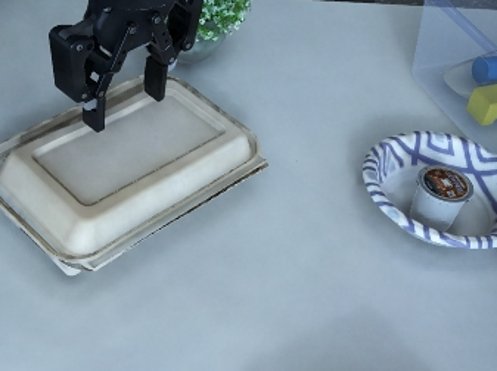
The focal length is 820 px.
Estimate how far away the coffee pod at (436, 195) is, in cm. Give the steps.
Actual size ≈ 4.1 cm
Opposite edges: (417, 186), (460, 207)
Size in pixels = √((460 - 417)² + (207 - 186)²) = 48 px
Distance = focal length · actual size / size in pixels = 820 · 4.1 / 48 = 70.0 cm
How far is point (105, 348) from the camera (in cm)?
63.2
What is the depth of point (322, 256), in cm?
71.4
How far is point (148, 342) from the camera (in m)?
0.638
